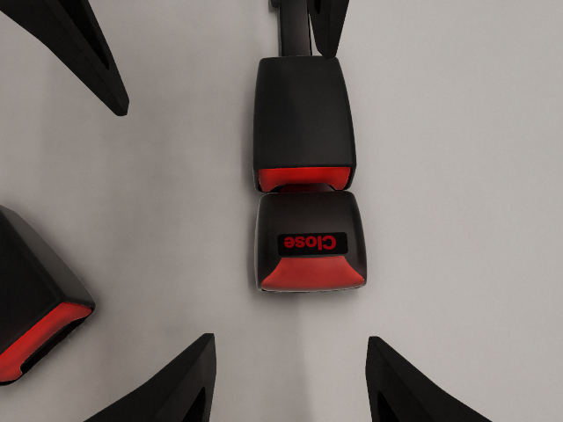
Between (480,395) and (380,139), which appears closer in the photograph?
(480,395)

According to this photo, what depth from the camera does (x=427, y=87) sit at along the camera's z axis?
0.221 metres

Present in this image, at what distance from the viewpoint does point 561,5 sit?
0.240 m

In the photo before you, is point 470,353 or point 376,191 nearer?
point 470,353

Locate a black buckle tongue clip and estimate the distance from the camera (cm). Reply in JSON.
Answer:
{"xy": [318, 243], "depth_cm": 16.0}

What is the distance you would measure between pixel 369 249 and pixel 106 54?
0.143 meters

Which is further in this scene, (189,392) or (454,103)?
(454,103)

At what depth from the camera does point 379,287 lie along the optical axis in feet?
0.604

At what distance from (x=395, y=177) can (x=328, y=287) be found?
0.254ft

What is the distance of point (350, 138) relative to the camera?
17.5 centimetres

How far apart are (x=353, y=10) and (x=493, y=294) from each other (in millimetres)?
189

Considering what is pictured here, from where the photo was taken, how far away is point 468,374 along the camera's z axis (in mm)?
171

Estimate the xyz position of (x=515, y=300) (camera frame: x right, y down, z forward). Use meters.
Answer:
(0.115, 0.044, 0.181)

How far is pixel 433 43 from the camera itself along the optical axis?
23.1 centimetres

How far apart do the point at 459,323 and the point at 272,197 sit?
10.8 cm

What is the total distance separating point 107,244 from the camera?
19.3cm

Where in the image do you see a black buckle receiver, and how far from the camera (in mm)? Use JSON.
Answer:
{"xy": [315, 104], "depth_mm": 182}

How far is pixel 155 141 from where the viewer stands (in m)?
0.212

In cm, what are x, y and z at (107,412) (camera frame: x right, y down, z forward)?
(-3.1, 3.6, 6.5)
